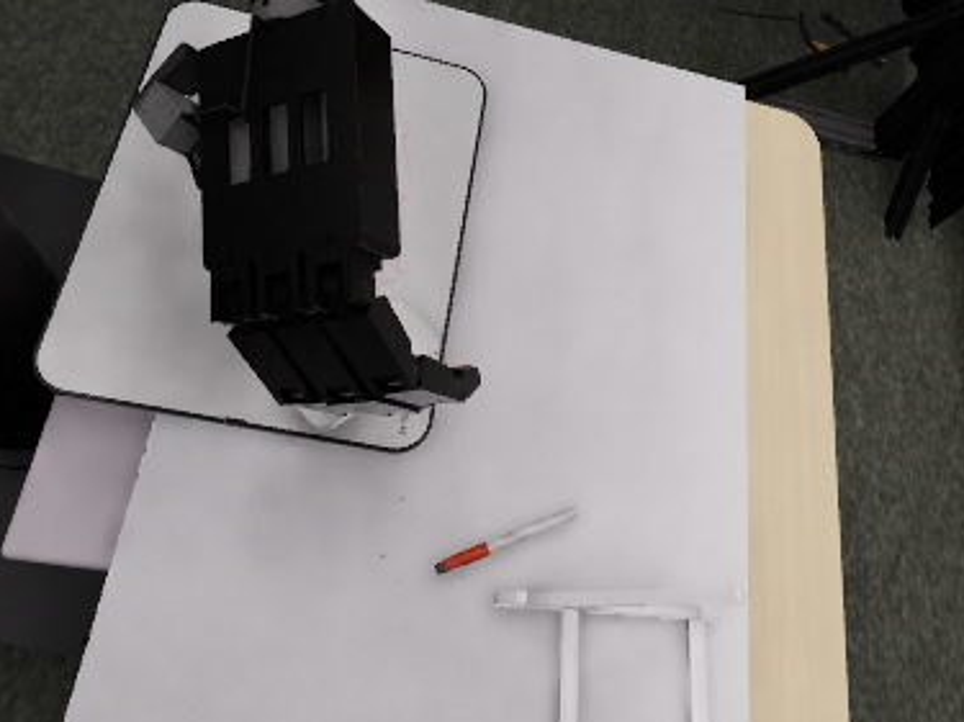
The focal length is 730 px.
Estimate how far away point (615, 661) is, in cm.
56.6
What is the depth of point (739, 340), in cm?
68.9
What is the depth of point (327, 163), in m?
0.378
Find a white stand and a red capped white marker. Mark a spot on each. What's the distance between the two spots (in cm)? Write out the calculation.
White stand: at (695, 697), depth ≈ 56.1 cm
Red capped white marker: at (561, 517), depth ≈ 58.3 cm
Offset in the image plane ≈ 17.0 cm
Depth offset = 58.3 − 56.1 = 2.2 cm
Straight-line distance = √(offset in the image plane² + depth offset²) = √(17.0² + 2.2²) = 17.1 cm
